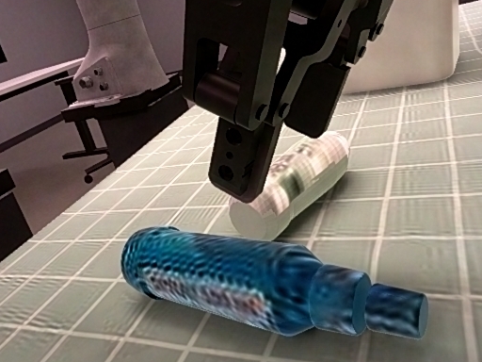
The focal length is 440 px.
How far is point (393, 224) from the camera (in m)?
0.26
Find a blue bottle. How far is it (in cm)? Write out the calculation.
Pixel: (194, 265)
Edge pixels: (239, 321), (251, 239)
Span in pixels = sqrt((251 - 239)**2 + (321 - 239)**2) = 83 px
True span ~ 3.8 cm
Depth = focal length * true span / span in pixels = 440 * 3.8 / 83 = 20.1 cm
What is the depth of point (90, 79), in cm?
89.1
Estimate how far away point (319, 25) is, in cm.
13.1
